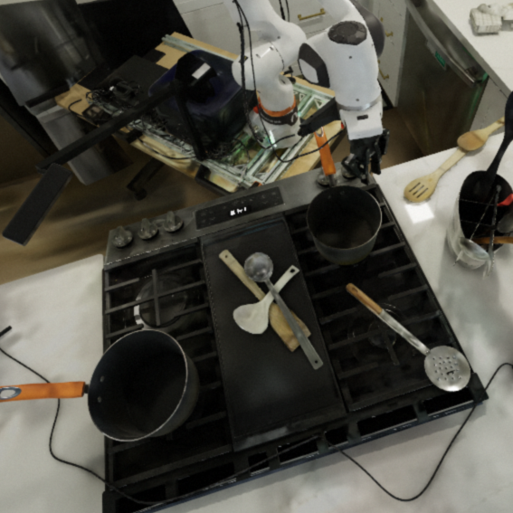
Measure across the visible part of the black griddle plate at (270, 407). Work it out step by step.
True size ≈ 49.3 cm
Edge pixels: (226, 229), (290, 434)
Size in the image = √((290 − 226)² + (434 − 229)²) = 215 px
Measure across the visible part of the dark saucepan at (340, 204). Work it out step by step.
True size ≈ 15.5 cm
Edge pixels: (310, 230), (360, 188)
Size in the image = √((360 − 310)² + (230 − 188)²) = 65 px
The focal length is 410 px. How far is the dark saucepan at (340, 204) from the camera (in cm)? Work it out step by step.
Distance from the camera = focal length × true size / size in the image = 410 × 15.5 / 65 = 97.8 cm
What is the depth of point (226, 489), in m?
0.795
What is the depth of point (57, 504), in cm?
81.6
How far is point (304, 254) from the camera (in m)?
1.016
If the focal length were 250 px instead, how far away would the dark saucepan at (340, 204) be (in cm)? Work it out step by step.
Distance from the camera = focal length × true size / size in the image = 250 × 15.5 / 65 = 59.6 cm
